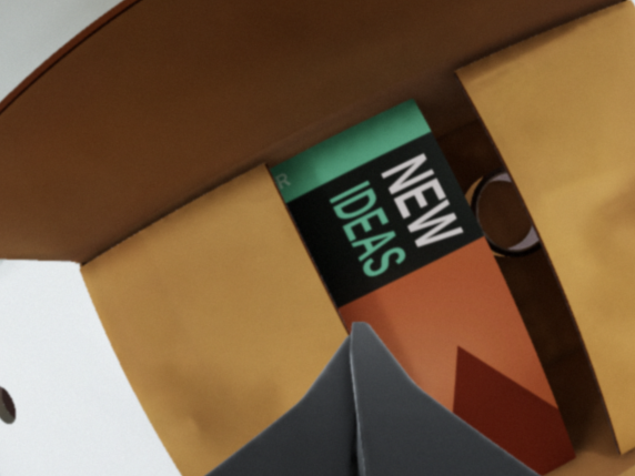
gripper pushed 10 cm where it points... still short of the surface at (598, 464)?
No.
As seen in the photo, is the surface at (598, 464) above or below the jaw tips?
In the photo, the surface at (598, 464) is below the jaw tips.
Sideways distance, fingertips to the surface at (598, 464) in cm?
That's 16.1 cm to the right.
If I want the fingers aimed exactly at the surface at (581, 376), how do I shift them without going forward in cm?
Jog 21.2 cm to the right and 21.1 cm down.
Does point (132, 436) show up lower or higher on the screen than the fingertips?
Point (132, 436) is lower in the image.
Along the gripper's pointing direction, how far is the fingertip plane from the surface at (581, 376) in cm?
Something like 20.9 cm.
